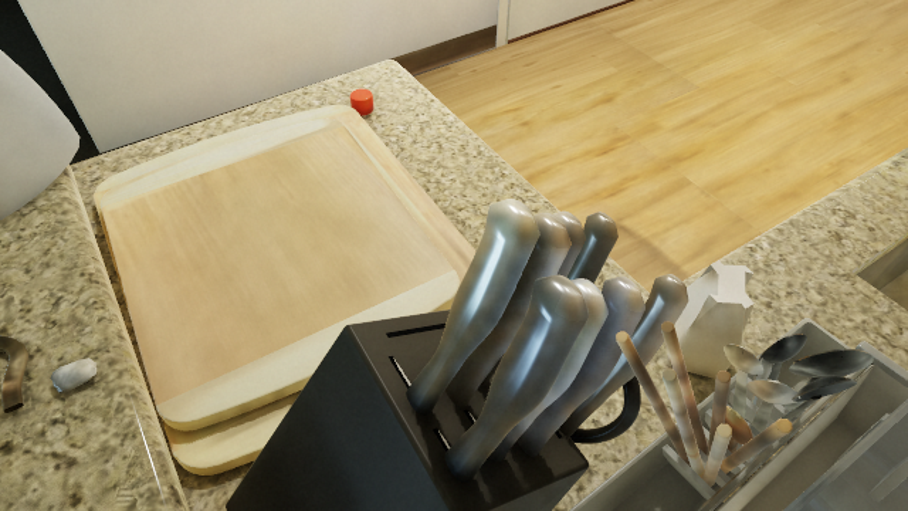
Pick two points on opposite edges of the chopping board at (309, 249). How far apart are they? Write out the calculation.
Real size: about 29.6 cm
Edges: (130, 316), (409, 212)
Size in the image = sqrt((409 - 130)^2 + (316 - 212)^2) = 298 px
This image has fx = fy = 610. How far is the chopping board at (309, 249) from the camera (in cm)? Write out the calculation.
Distance from the camera = focal length * real size / size in the image = 610 * 29.6 / 298 = 60.6 cm
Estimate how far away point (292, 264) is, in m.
0.626
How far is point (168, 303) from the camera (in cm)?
59.3
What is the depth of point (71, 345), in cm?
46.5
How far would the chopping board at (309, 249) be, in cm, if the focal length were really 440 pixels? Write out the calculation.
Distance from the camera = focal length * real size / size in the image = 440 * 29.6 / 298 = 43.7 cm
